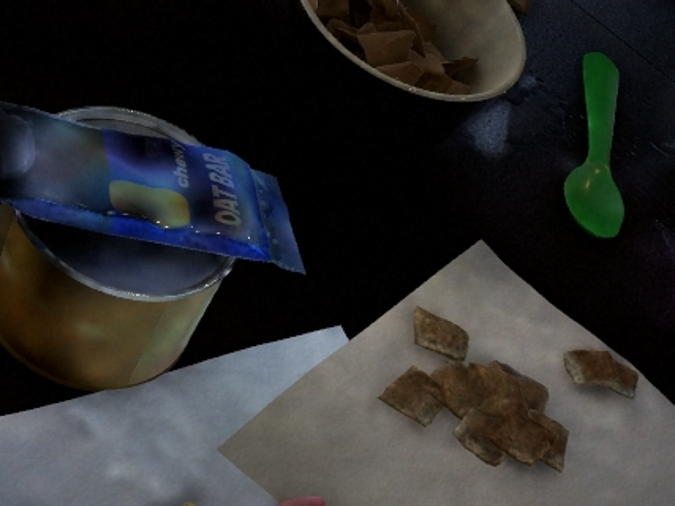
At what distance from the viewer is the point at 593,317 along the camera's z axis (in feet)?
1.958

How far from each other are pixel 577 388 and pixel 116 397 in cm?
20.5

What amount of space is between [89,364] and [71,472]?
3.8 cm

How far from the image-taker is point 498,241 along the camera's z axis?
605 millimetres

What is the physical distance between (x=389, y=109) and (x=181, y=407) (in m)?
0.163

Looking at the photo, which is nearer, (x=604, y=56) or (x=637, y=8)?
(x=604, y=56)

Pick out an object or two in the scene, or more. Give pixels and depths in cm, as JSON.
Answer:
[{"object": "blue packet", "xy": [29, 158], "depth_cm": 41.9}, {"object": "green spoon", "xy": [588, 211], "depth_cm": 64.0}]

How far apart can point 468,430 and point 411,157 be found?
15.5 cm

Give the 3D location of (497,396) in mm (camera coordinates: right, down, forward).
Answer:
(65, 59, 531)

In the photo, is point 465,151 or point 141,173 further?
point 465,151

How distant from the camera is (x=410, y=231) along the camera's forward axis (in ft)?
1.923

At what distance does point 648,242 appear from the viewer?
646 millimetres

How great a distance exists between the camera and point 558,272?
607 millimetres

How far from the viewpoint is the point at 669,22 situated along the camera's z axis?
0.787 m

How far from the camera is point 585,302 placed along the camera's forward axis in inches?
23.66

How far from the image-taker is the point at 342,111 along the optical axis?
571 millimetres

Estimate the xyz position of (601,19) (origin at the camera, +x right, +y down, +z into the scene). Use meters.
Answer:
(0.155, -0.137, 0.759)

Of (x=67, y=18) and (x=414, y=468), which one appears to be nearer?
(x=414, y=468)
